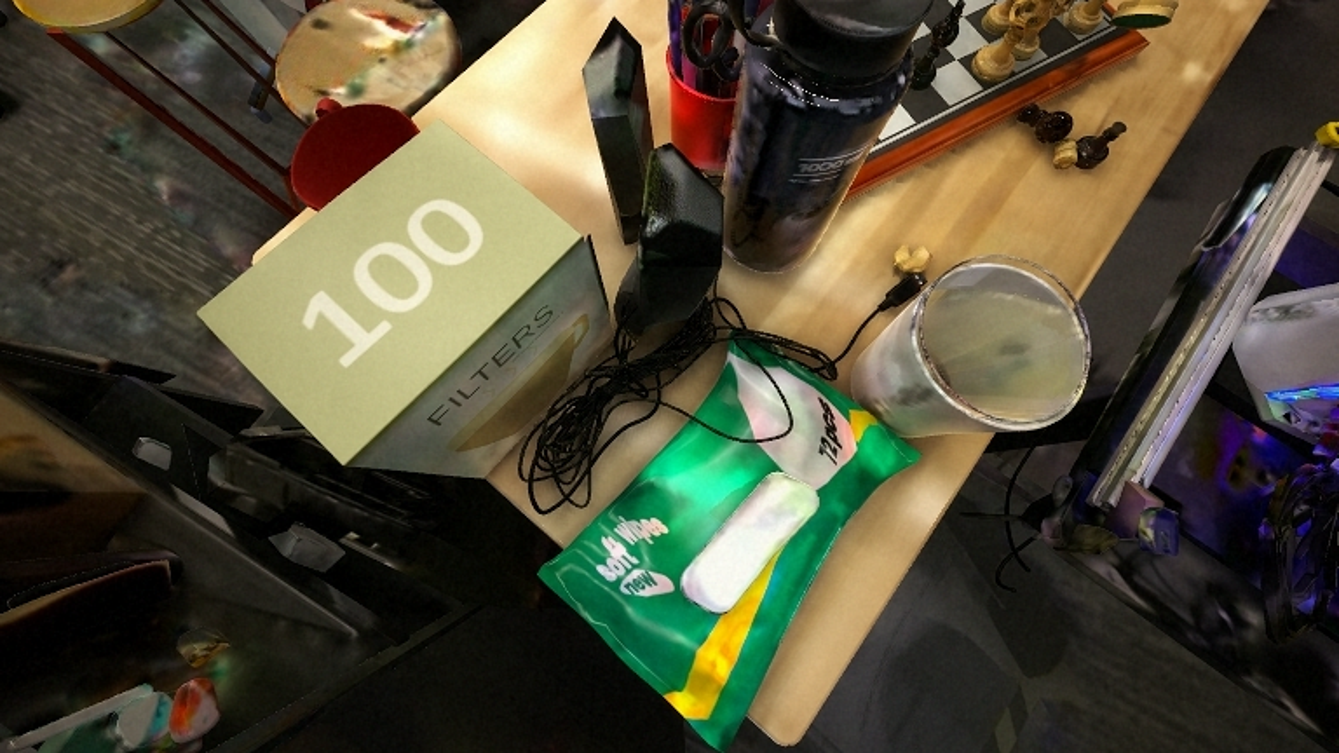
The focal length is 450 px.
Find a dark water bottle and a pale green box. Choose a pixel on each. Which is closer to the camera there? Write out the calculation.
Dark water bottle: pixel (773, 197), depth ≈ 29.9 cm
Pale green box: pixel (393, 328), depth ≈ 21.8 cm
Comparison: 21.8 < 29.9
Closer: pale green box
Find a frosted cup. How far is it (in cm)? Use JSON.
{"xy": [1038, 366], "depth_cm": 27.9}
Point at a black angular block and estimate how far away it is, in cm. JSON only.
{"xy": [607, 105], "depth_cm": 23.8}
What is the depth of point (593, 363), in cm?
37.6
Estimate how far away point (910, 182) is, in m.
0.420
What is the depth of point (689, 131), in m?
0.384
